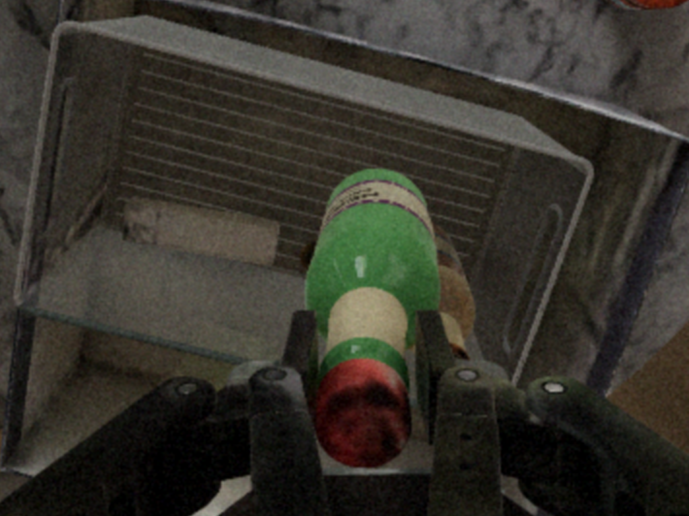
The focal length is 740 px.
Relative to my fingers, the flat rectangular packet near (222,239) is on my left.
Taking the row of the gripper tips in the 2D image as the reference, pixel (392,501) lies below it.
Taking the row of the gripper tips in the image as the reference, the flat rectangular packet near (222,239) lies above it.
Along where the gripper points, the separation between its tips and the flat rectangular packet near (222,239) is 24.7 cm.
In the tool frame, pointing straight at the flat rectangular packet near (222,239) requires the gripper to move down.
